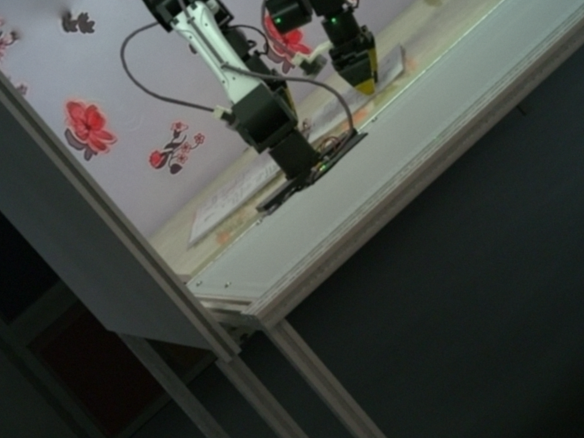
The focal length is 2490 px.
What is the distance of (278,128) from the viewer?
4.01 meters

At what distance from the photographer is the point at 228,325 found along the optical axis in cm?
378.3

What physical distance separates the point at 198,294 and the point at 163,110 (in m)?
0.98

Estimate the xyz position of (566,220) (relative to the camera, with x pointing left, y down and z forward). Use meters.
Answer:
(-0.669, 0.003, 6.046)

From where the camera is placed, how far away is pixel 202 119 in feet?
15.67

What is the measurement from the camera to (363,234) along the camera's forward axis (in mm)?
3431

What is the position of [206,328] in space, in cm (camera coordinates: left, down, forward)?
(12.7, 16.2, 367.3)

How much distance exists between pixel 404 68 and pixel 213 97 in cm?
63.4

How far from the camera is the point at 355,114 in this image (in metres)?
4.21

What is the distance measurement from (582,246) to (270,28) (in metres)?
1.25

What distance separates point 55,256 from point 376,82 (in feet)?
2.24

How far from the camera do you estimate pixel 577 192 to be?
620.4 centimetres

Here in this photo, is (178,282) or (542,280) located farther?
(542,280)

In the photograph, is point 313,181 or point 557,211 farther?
point 557,211

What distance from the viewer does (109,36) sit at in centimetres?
473.7

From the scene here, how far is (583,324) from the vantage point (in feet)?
17.12

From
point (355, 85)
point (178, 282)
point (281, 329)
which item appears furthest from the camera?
point (355, 85)
